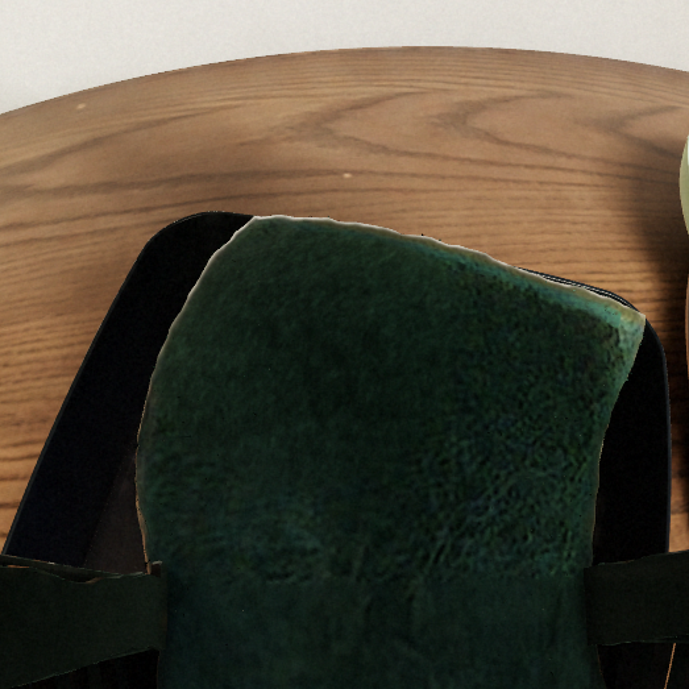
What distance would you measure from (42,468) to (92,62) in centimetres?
30.2

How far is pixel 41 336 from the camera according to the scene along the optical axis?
0.674 ft

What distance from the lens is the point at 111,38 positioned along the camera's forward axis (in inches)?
11.32

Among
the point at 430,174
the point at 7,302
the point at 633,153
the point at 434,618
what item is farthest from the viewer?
the point at 633,153

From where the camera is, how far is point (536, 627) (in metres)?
0.052

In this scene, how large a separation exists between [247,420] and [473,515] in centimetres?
3.0

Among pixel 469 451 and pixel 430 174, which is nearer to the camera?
pixel 469 451

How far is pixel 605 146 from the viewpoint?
28.1cm

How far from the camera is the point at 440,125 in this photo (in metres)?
0.282

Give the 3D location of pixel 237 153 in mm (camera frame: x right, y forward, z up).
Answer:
(-57, 267, 105)

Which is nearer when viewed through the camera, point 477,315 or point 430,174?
point 477,315

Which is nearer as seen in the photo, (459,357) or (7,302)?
(459,357)

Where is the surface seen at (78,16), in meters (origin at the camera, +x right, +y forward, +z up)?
(-0.172, 0.266, 0.221)

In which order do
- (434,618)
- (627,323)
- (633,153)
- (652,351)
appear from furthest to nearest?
(633,153)
(652,351)
(627,323)
(434,618)

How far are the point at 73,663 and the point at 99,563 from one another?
145mm

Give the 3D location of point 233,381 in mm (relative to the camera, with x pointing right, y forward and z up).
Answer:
(-15, 68, -5)

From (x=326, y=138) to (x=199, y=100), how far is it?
9.4 centimetres

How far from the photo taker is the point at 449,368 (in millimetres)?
67

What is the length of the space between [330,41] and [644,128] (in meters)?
0.227

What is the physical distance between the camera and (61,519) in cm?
14.0

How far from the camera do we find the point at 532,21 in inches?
12.69

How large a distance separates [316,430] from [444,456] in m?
0.016

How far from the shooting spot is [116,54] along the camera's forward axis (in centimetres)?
29.9
